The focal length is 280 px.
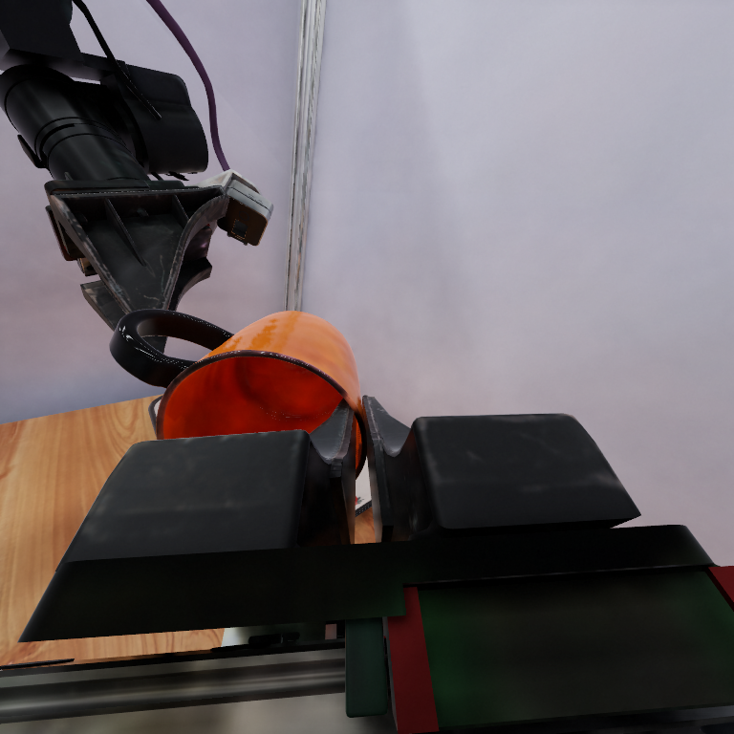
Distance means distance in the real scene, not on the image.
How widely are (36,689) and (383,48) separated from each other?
1.960 feet

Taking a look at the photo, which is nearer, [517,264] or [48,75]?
[48,75]

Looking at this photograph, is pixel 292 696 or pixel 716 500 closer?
pixel 292 696

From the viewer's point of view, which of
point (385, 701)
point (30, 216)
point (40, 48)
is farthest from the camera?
point (30, 216)

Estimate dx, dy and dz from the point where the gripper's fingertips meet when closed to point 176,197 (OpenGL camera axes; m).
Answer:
(-0.127, 0.132, -0.051)

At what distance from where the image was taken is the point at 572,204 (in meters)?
0.266

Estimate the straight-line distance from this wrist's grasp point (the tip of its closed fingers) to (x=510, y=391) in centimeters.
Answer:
26.3

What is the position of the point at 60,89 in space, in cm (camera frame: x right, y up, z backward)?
(-21.7, 19.7, -19.7)

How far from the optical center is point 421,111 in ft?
1.183

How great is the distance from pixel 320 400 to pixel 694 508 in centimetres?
33.3

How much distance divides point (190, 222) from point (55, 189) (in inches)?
2.50

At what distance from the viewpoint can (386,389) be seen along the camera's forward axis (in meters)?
0.487

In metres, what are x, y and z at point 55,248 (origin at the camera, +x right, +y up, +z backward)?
(-0.431, 0.165, -0.384)

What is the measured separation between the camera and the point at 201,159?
0.270 m

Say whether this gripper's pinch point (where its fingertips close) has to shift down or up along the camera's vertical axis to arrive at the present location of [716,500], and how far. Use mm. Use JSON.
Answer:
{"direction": "down", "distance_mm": 96}

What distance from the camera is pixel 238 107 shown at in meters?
0.451

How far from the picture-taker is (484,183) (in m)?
0.320

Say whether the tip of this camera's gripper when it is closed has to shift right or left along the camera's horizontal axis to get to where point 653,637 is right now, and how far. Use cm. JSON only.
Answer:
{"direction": "right", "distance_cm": 2.7}

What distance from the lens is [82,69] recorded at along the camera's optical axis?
0.663ft

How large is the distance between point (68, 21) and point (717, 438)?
555 millimetres

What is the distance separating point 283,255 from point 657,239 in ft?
1.893

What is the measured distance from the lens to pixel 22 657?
0.634 feet

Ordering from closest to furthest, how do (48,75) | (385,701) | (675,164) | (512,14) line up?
1. (385,701)
2. (48,75)
3. (675,164)
4. (512,14)

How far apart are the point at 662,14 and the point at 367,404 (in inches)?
14.66

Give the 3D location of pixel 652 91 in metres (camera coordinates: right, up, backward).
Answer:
(0.226, 0.219, -0.220)

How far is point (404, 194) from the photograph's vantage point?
39.9 cm
